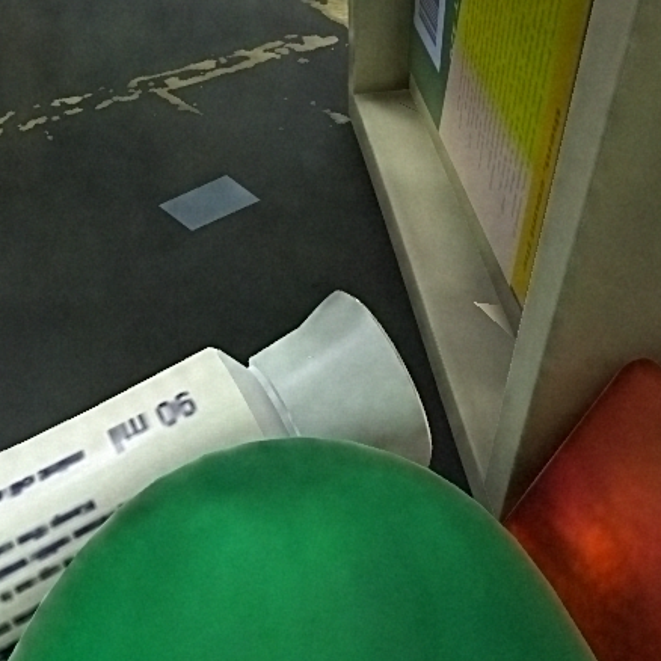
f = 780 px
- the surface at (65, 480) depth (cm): 9
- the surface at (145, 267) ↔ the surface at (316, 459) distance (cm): 12
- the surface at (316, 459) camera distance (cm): 7
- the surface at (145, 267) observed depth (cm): 18
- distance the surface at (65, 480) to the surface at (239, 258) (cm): 9
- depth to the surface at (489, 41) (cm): 14
